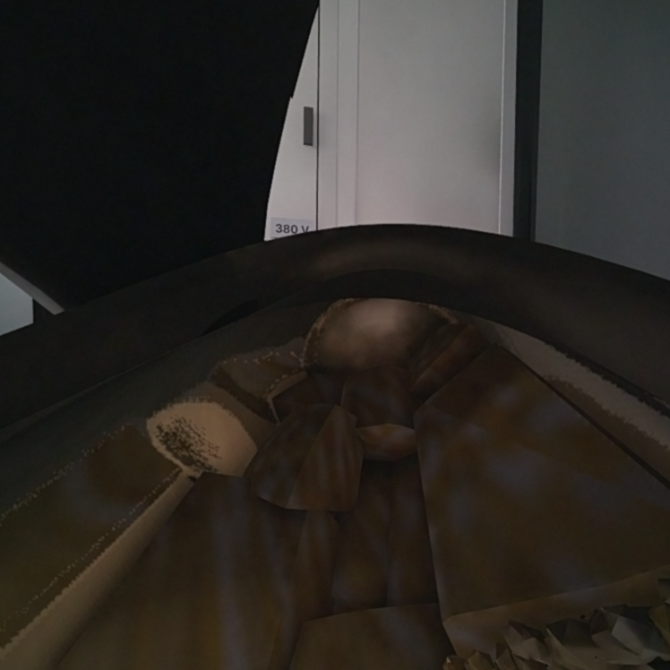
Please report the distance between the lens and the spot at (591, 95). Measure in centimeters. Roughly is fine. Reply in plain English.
Estimated at 91cm.
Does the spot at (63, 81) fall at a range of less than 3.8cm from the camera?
yes
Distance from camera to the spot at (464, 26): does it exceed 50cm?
yes
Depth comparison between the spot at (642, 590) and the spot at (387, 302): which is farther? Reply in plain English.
The spot at (387, 302), by depth.
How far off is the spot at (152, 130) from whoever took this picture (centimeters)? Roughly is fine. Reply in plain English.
The depth is 2cm.
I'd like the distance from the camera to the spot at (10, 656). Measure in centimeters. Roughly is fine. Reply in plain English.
Close to 2cm.
